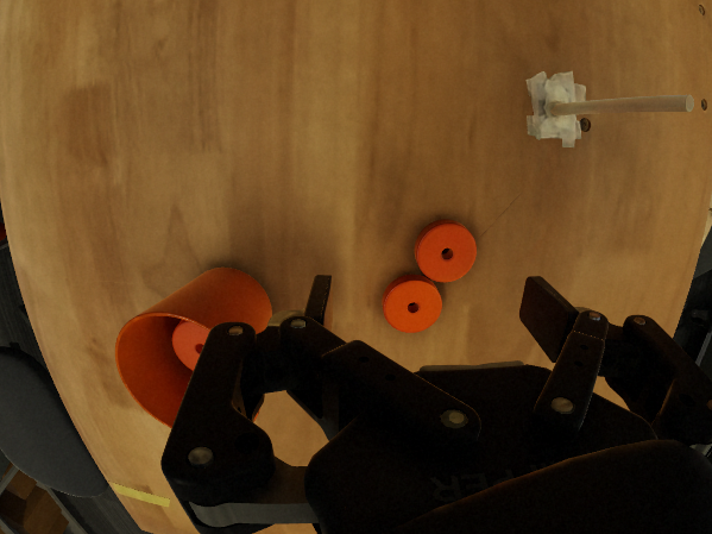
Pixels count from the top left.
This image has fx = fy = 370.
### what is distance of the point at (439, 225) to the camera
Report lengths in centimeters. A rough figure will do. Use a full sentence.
The point at (439, 225) lies at roughly 21 centimeters from the camera.

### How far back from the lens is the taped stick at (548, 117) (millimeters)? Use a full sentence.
The taped stick at (548, 117) is at a depth of 188 millimeters.

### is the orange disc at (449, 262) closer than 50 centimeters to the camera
yes

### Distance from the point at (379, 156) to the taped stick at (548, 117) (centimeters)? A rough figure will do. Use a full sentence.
A straight line from the taped stick at (548, 117) to the point at (379, 156) would be 11 centimeters long.

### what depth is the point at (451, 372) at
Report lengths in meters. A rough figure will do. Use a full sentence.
In camera coordinates, the point at (451, 372) has a depth of 0.09 meters.

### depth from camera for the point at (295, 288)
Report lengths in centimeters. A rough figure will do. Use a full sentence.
The camera is separated from the point at (295, 288) by 23 centimeters.

